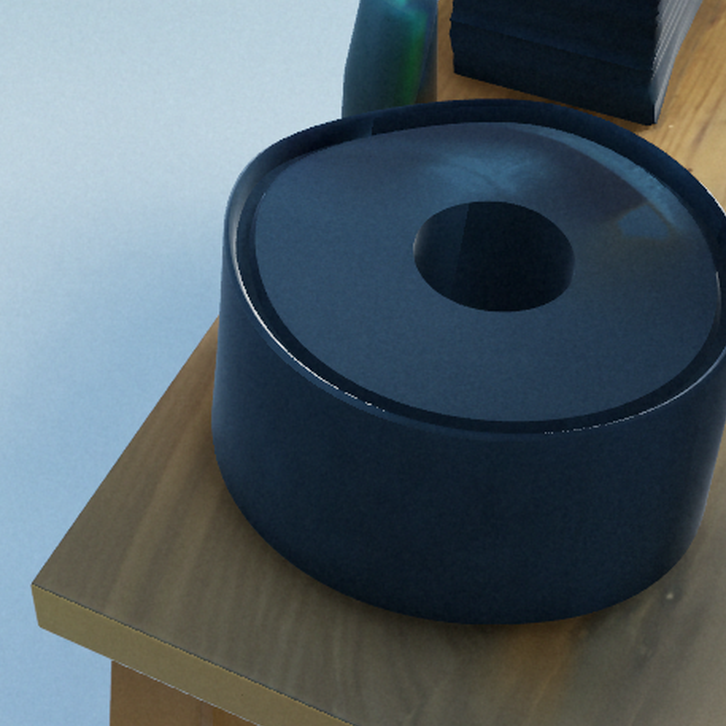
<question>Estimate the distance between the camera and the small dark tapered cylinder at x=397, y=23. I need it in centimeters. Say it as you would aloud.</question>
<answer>One hundred forty-six centimetres.</answer>
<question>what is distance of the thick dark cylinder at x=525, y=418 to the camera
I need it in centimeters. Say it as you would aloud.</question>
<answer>One hundred twenty-nine centimetres.</answer>
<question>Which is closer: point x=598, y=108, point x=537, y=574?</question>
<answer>Point x=537, y=574.</answer>
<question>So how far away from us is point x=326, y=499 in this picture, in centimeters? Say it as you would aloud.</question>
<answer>One hundred thirty-two centimetres.</answer>
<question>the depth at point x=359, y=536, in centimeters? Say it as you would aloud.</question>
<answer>One hundred thirty-three centimetres.</answer>
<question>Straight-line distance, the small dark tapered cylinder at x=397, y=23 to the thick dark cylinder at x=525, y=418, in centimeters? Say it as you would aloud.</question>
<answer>Twenty-three centimetres.</answer>
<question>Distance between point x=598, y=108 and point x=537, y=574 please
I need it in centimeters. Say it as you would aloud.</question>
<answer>Thirty centimetres.</answer>
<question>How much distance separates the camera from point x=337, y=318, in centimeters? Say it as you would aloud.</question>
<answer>One hundred thirty-three centimetres.</answer>
